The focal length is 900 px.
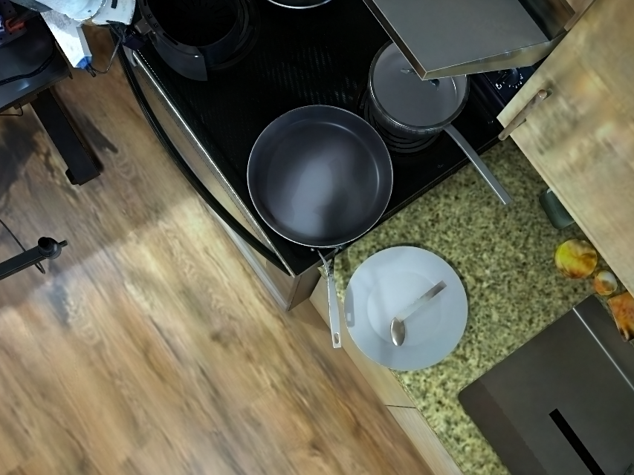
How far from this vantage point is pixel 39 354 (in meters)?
2.829

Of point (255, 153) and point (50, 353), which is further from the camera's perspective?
point (50, 353)

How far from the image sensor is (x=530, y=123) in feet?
4.506

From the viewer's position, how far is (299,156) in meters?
1.976

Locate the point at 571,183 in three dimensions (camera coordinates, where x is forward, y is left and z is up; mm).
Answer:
(1374, -391, 83)

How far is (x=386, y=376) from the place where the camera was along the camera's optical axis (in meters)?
2.329

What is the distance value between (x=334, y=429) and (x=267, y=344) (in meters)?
0.344

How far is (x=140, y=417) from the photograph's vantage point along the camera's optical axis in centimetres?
281.5

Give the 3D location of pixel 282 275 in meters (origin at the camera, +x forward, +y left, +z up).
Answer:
(2.196, 0.086, -0.094)

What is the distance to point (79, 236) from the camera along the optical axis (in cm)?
290.1

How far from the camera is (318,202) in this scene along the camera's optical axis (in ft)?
6.434

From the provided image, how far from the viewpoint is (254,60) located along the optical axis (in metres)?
2.022

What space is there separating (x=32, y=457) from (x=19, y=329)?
1.308ft

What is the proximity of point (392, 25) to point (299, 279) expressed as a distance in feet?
3.185

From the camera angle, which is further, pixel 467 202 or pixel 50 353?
pixel 50 353

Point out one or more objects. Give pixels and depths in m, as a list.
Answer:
- metal pot (403, 132): 1.953 m
- dark frying pan (340, 156): 1.981 m

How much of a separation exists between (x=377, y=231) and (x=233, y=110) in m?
0.423
